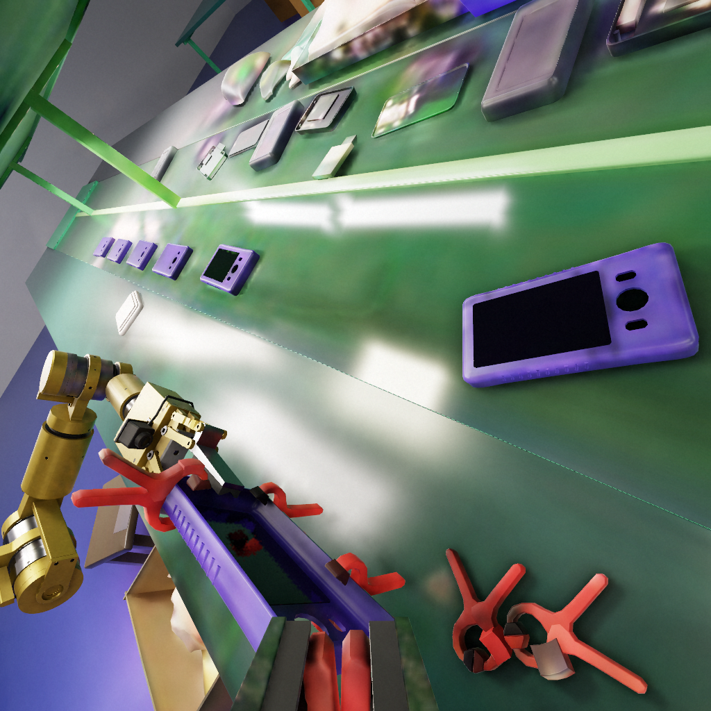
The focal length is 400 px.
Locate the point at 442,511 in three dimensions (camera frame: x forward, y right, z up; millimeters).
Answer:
(413, 90, -160)

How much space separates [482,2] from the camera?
71.6 centimetres

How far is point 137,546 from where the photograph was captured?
1.333 meters

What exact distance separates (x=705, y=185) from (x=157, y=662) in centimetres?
119.8

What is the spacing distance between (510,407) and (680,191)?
26.9 cm

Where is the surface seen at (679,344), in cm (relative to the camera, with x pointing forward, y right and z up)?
(32.4, 26.1, 0.9)

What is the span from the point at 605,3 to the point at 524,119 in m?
0.196

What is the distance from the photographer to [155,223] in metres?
1.648

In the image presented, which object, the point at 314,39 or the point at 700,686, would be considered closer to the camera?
the point at 700,686

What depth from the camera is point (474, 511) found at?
1.290 feet

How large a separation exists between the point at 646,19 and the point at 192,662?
4.476 ft

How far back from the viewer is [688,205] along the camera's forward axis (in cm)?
38.5

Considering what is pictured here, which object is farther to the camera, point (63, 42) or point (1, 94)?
point (63, 42)

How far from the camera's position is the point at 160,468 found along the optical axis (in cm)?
41.2

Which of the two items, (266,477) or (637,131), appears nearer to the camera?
(637,131)

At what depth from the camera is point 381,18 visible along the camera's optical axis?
3.008ft

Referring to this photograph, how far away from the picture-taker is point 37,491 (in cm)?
59.0
